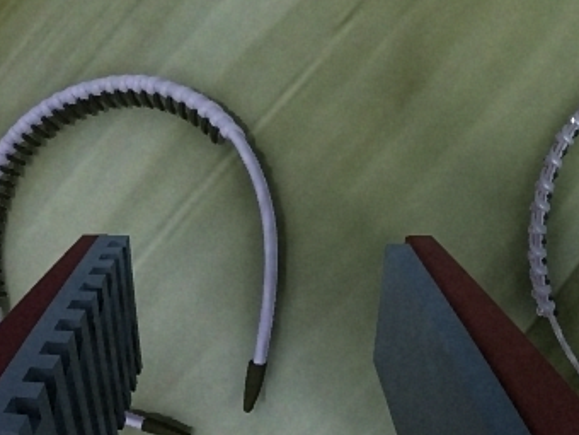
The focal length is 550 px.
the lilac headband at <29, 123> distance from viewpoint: 20.2 centimetres
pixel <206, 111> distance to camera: 19.3 centimetres
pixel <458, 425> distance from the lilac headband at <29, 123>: 20.7 centimetres
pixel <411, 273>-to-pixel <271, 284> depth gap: 12.4 centimetres
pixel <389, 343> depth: 6.7 centimetres
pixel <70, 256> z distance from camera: 6.2 centimetres
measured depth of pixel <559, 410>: 3.6 centimetres
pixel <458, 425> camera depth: 4.2 centimetres
